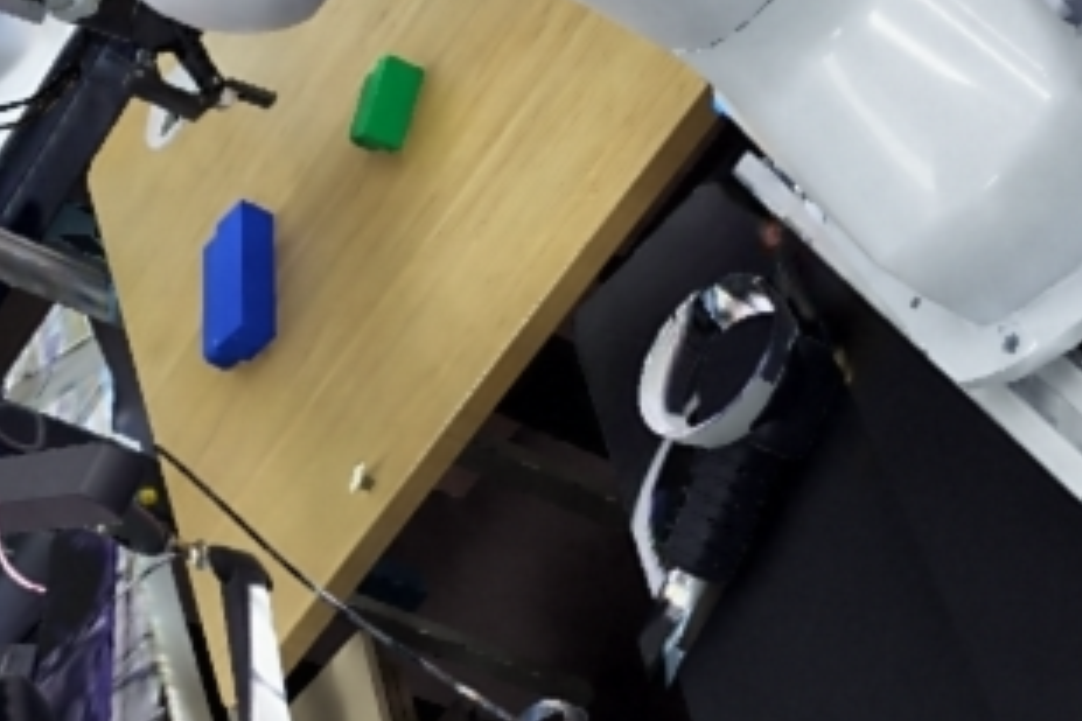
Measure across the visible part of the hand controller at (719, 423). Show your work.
True span ≈ 8.2 cm
Edges: (641, 378), (780, 459)
Apparent span = √((780 − 641)² + (459 − 378)²) = 161 px
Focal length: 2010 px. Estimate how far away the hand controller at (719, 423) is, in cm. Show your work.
Distance from the camera = focal length × true span / apparent span = 2010 × 8.2 / 161 = 102.4 cm
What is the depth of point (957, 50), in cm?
73.5
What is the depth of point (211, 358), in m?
1.549
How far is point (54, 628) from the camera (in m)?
1.680
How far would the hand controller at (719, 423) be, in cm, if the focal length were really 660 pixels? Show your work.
Distance from the camera = focal length × true span / apparent span = 660 × 8.2 / 161 = 33.6 cm
